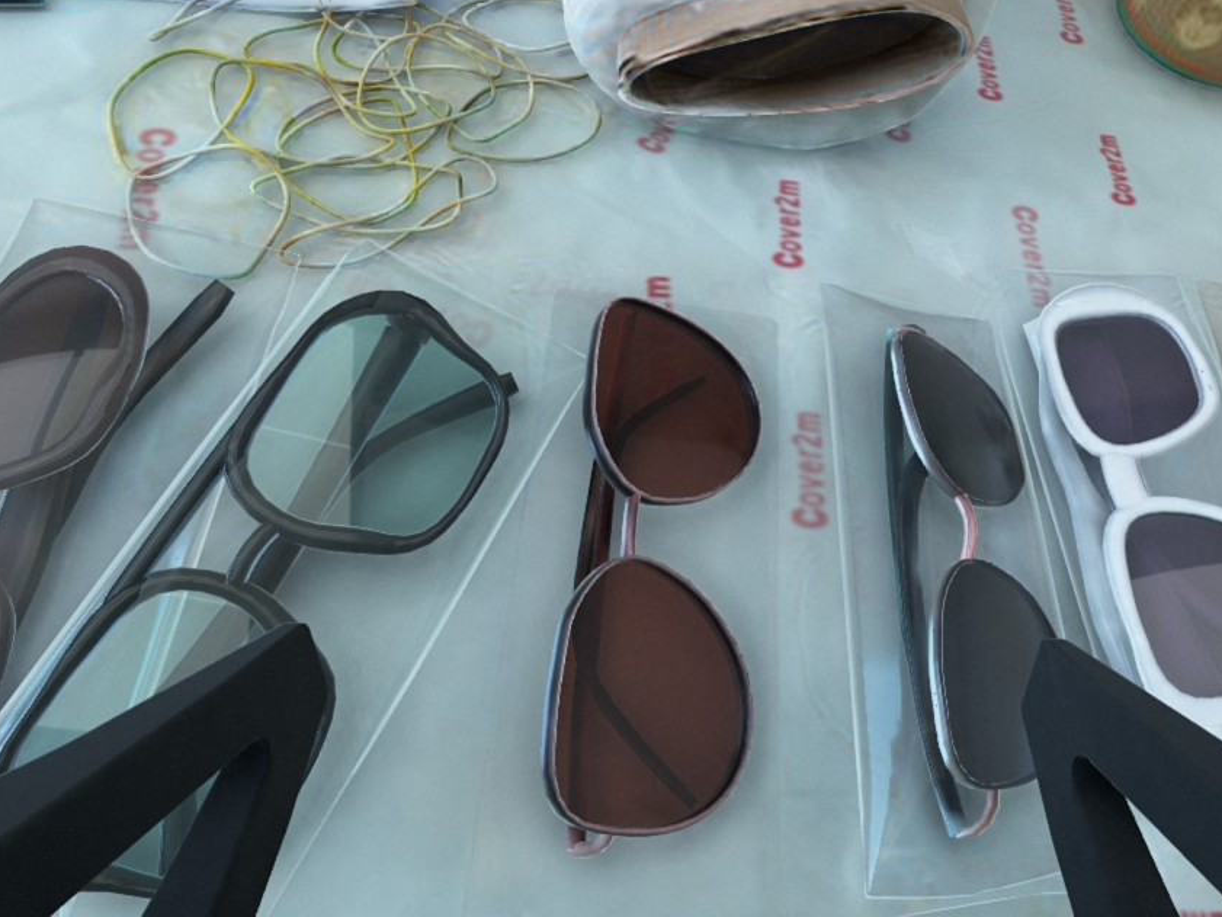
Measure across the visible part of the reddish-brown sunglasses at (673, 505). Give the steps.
Physical size: about 13.5 cm
Edges: (634, 836), (696, 322)
Apparent size = sqrt((696 - 634)^2 + (836 - 322)^2) = 518 px
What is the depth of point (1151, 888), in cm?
9.1
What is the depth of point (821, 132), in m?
0.287
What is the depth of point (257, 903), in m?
0.097
